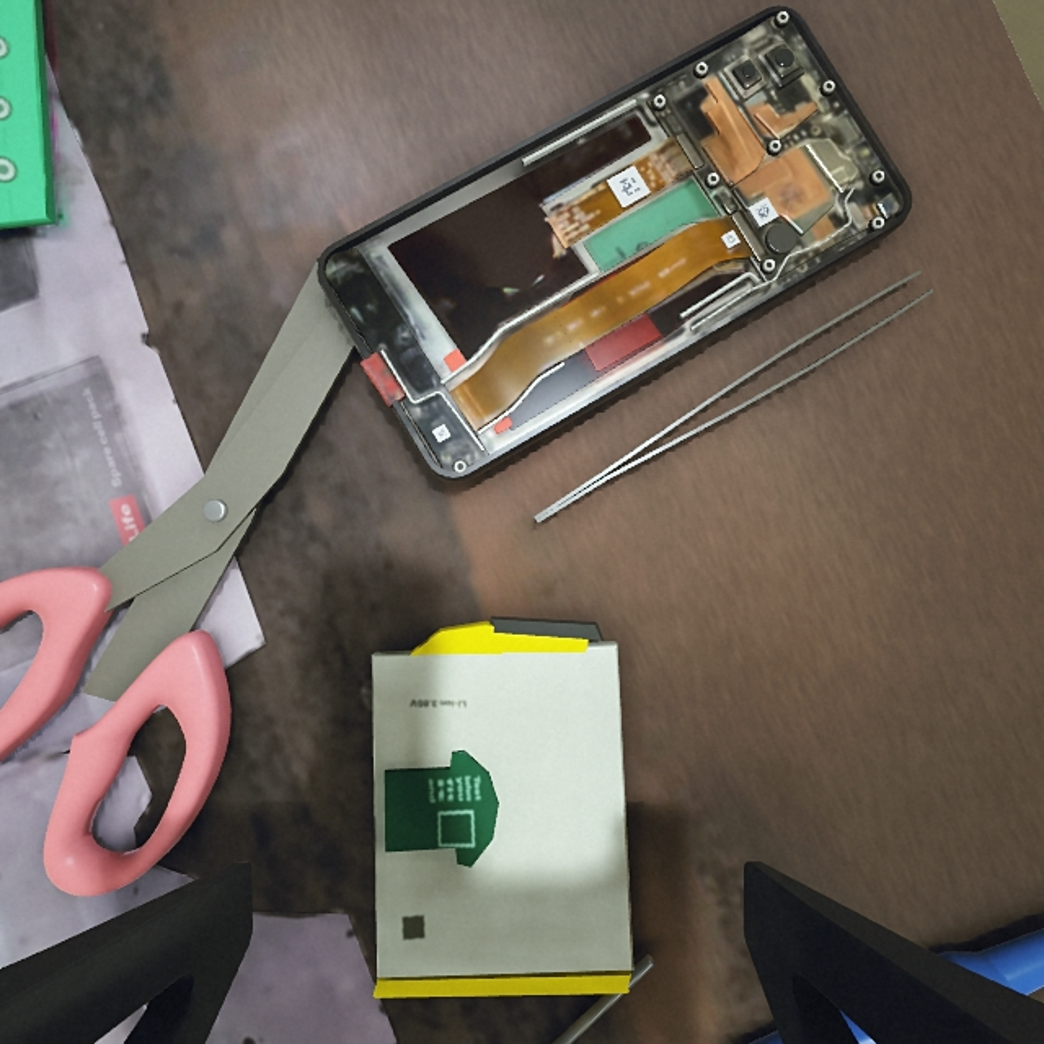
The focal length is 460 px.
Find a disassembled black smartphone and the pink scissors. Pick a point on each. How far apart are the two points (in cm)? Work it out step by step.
Disassembled black smartphone: pixel (597, 286), depth ≈ 12.8 cm
Pink scissors: pixel (165, 594), depth ≈ 13.1 cm
Gap in the image plane ≈ 15.0 cm
Depth gap = 13.1 - 12.8 = 0.3 cm
Distance = √(gap in the image plane² + depth gap²) = √(15.0² + 0.3²) = 15.0 cm
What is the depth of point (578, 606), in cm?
13.6
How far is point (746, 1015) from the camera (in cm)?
13.3
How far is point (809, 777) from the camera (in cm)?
13.5
